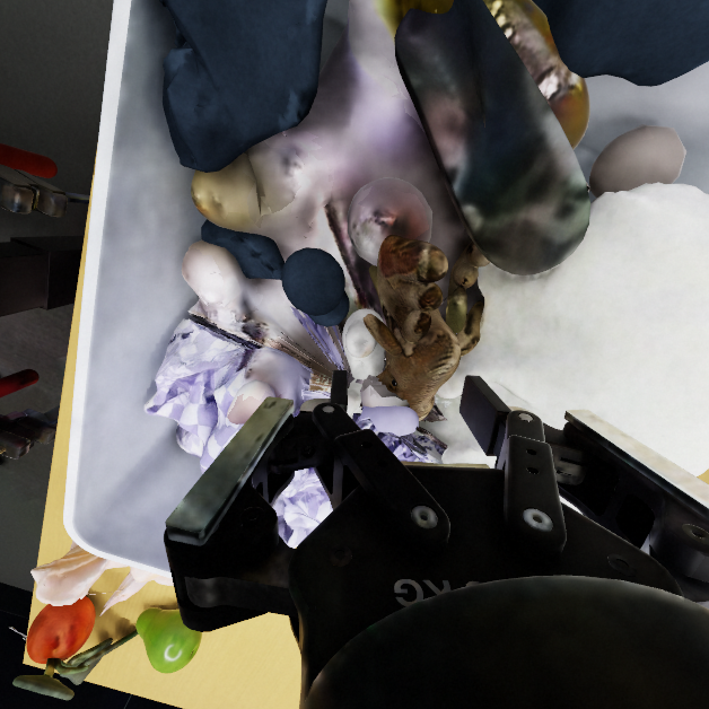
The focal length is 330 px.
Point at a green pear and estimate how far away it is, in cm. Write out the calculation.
Position in the image: (159, 636)
Opposite edges: (141, 613), (189, 661)
Apparent size = sqrt((189 - 141)^2 + (661 - 613)^2) = 68 px
Physical size ≈ 9.7 cm
Distance from the camera = focal length * physical size / apparent size = 330 * 9.7 / 68 = 47.1 cm
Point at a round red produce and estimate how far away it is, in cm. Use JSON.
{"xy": [51, 626], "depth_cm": 42.5}
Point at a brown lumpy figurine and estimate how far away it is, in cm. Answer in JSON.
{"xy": [412, 285], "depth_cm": 14.9}
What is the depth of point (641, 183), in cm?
19.1
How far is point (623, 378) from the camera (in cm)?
16.1
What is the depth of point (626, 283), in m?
0.158
